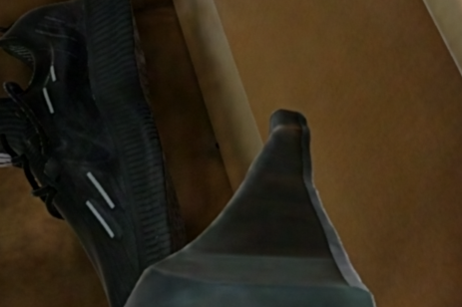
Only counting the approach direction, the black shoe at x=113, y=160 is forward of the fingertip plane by 16.7 cm.
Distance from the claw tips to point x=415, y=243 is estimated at 6.1 cm.
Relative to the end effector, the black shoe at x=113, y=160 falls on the left.
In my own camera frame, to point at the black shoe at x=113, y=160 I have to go down.
